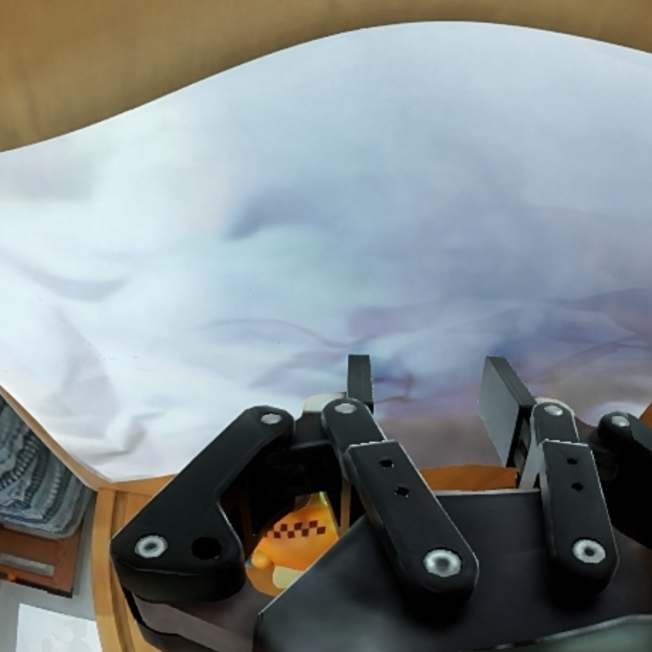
Q: Give me the range from the camera to the surface at column 134, row 36. [cm]
A: about 7.5 cm
Q: What's the distance to the surface at column 183, row 208 from the camera position? [cm]
A: about 9.7 cm
Q: what depth is the surface at column 567, row 337 at
[cm]
A: about 14.1 cm
Q: Depth estimate for the surface at column 141, row 91, please. [cm]
A: about 8.6 cm
